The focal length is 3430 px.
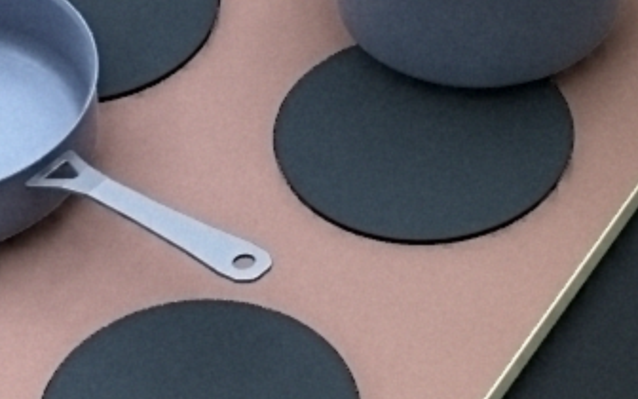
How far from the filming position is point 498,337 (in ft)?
3.713

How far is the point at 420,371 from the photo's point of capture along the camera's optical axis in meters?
1.122

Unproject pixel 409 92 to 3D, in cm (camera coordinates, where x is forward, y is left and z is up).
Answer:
(121.2, -3.2, 3.8)

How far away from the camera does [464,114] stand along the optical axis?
120.2 cm

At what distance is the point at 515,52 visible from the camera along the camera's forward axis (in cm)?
119.2

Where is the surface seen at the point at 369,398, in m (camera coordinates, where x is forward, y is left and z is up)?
(1.115, -0.016, -0.064)

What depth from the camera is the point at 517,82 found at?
120.4cm

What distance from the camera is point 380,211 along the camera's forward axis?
117.1 centimetres

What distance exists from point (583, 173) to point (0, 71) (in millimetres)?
213

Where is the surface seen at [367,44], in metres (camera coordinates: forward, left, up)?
(1.215, -0.017, 0.055)

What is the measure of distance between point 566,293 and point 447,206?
54mm

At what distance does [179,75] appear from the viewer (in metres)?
1.227

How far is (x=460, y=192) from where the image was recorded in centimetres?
117.6

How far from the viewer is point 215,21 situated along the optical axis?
124.6 centimetres
